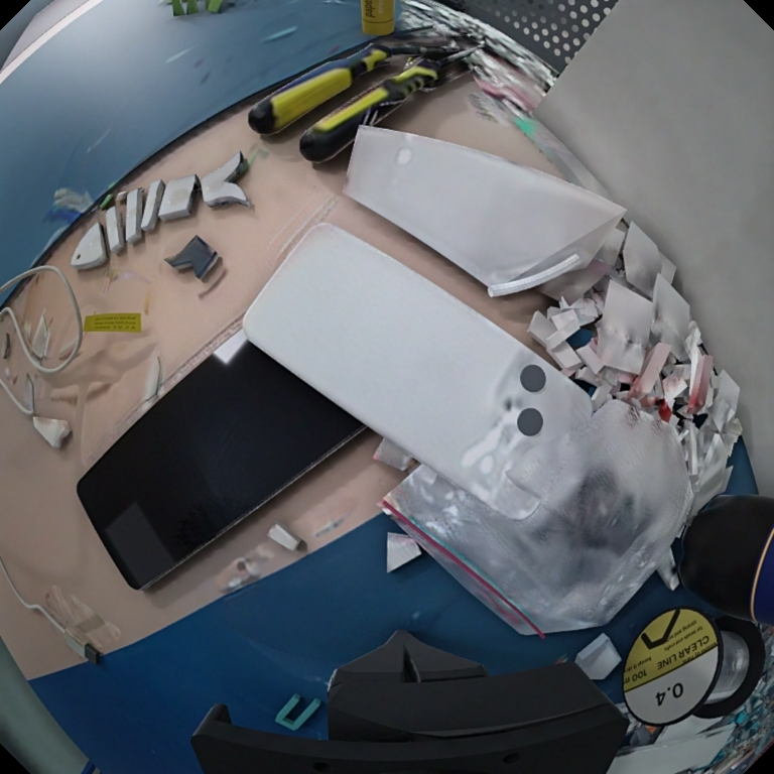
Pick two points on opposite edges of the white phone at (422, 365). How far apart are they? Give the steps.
Real span ≈ 6.1 cm
Edges: (376, 432), (464, 304)
Span in the image = √((464 - 376)² + (432 - 304)²) = 155 px
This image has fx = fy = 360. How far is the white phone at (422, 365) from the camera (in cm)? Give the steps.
Distance = focal length · real span / span in the image = 360 · 6.1 / 155 = 14.2 cm
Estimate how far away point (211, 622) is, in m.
0.142
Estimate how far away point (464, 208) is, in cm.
14.6
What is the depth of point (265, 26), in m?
0.194
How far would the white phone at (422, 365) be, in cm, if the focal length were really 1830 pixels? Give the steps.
Distance = focal length · real span / span in the image = 1830 · 6.1 / 155 = 72.0 cm
